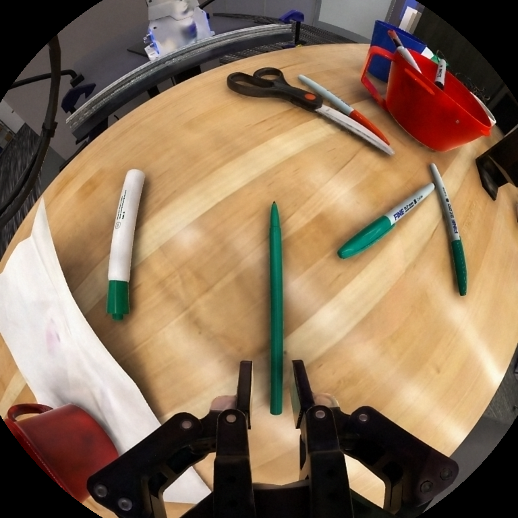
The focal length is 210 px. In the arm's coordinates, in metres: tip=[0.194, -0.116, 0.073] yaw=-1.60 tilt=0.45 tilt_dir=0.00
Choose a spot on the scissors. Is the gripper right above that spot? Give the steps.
Scissors: pixel (270, 88)
Spot straight below the gripper: (270, 368)
Gap right in the image ≈ 0.004 m
Gap up in the image ≈ 0.245 m
Image right, in the arm's axes = (cos(yaw), sin(yaw)) = (cos(-1.60), sin(-1.60)) = (-0.029, -1.000)
Image up, in the arm's axes = (-sin(yaw), cos(yaw)) = (1.000, -0.029)
Move = gap right * image right + gap up * image up = 0.004 * (-0.029, -1.000) + 0.245 * (1.000, -0.029) = (0.245, -0.011) m
Target = tip + move = (0.194, -0.116) + (0.245, -0.011) = (0.439, -0.127) m
Distance to move = sqrt(0.245^2 + (-0.011)^2) = 0.245 m
Lined up (within 0.02 m)? 0.245 >= 0.02, so no
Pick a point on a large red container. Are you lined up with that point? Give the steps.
Large red container: pixel (413, 91)
Spot straight below the gripper: (270, 368)
Gap right in the image ≈ 0.141 m
Gap up in the image ≈ 0.224 m
Image right, in the arm's axes = (cos(yaw), sin(yaw)) = (cos(-1.60), sin(-1.60)) = (-0.029, -1.000)
Image up, in the arm's axes = (-sin(yaw), cos(yaw)) = (1.000, -0.029)
Move = gap right * image right + gap up * image up = 0.141 * (-0.029, -1.000) + 0.224 * (1.000, -0.029) = (0.220, -0.147) m
Target = tip + move = (0.194, -0.116) + (0.220, -0.147) = (0.414, -0.263) m
Distance to move = sqrt(0.220^2 + (-0.147)^2) = 0.265 m
Lined up (within 0.02 m)? 0.265 >= 0.02, so no
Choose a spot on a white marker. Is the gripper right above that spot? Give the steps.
White marker: pixel (117, 260)
Spot straight below the gripper: (270, 368)
Gap right in the image ≈ -0.108 m
Gap up in the image ≈ 0.067 m
Image right, in the arm's axes = (cos(yaw), sin(yaw)) = (cos(-1.60), sin(-1.60)) = (-0.029, -1.000)
Image up, in the arm's axes = (-sin(yaw), cos(yaw)) = (1.000, -0.029)
Move = gap right * image right + gap up * image up = -0.108 * (-0.029, -1.000) + 0.067 * (1.000, -0.029) = (0.070, 0.106) m
Target = tip + move = (0.194, -0.116) + (0.070, 0.106) = (0.264, -0.010) m
Distance to move = sqrt(0.070^2 + 0.106^2) = 0.127 m
Lined up (within 0.02 m)? 0.127 >= 0.02, so no
